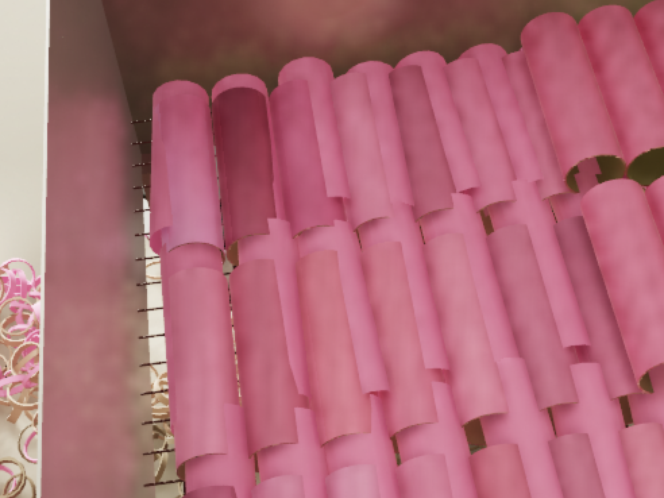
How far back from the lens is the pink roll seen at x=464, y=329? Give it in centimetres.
97.7 centimeters
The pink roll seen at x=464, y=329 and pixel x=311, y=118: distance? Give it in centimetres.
25.8 centimeters
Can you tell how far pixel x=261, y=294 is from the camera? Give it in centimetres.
100.3 centimeters
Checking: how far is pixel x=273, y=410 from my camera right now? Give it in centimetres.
94.3 centimeters
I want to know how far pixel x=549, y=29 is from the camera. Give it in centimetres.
110.0 centimeters
